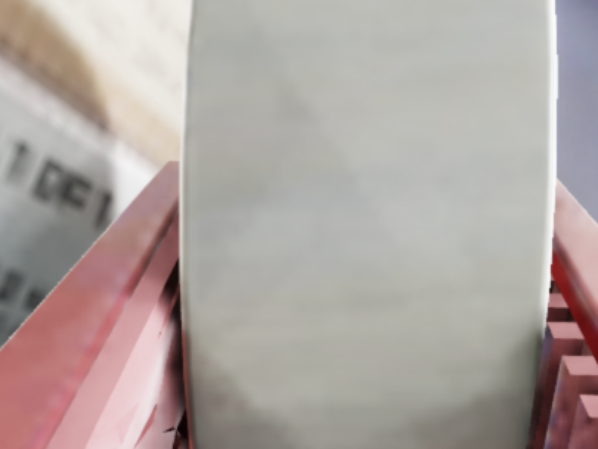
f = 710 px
> Depth estimate for the tape roll at (334,49), please. (Unit: centimeters) Number only.
4.9
> Camera distance of the spot at (197,108) (centimeters)? Number only.
4.9
> what's the real distance the tape roll at (334,49) to the spot at (220,434)
(Unit: centimeters) Number only.
2.9
> Could you work out the distance between the spot at (194,259) and the spot at (479,260) (centimeters)? Number only.
2.0
> From the camera, how far is the spot at (194,259) (centimeters)? Number only.
4.9
> Which is farther from the spot the photo was taken from, the spot at (279,139) or the spot at (2,312)?
spot at (2,312)
> How far does the spot at (479,260) lie from the point of view of this shot (centimeters)? Number only.
4.8
> depth of the spot at (220,434)
(Unit: centimeters) Number only.
5.2
